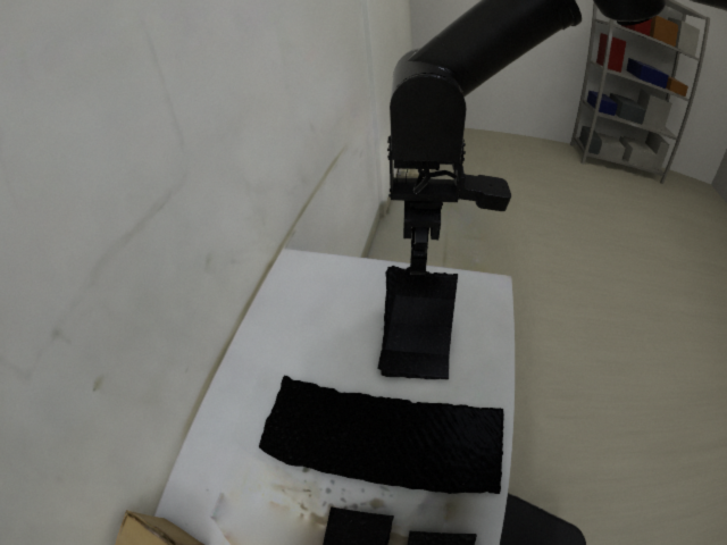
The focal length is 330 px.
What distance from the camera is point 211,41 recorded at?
1.477ft

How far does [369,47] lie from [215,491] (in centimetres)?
173.7

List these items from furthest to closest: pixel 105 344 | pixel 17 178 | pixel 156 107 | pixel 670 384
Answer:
pixel 670 384 > pixel 156 107 > pixel 105 344 > pixel 17 178

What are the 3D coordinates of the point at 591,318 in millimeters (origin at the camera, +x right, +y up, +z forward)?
(1193, -241, 1403)

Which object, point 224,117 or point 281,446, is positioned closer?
point 281,446

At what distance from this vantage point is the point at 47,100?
20.9 cm

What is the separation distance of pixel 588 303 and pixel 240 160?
5.747 ft

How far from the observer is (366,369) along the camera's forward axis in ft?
2.01

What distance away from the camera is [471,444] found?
48.4 cm

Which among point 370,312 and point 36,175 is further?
point 370,312

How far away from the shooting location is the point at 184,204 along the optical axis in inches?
19.51

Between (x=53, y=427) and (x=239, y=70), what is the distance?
27.80 inches

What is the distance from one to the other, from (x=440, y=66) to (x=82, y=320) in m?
0.53

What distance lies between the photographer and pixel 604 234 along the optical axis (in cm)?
180.9

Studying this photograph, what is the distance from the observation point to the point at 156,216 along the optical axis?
0.44 metres

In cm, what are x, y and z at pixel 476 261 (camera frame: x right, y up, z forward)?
(63.5, 6.1, 175.1)

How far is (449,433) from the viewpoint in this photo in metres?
0.50

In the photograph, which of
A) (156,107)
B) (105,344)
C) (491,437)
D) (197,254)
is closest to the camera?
(105,344)

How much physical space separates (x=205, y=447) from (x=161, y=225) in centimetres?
41.9

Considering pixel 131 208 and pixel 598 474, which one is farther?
pixel 598 474

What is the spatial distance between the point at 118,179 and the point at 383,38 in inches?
66.96

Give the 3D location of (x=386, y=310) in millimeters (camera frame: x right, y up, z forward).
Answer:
(46, -75, 635)

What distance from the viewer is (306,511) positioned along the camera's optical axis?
0.43 m
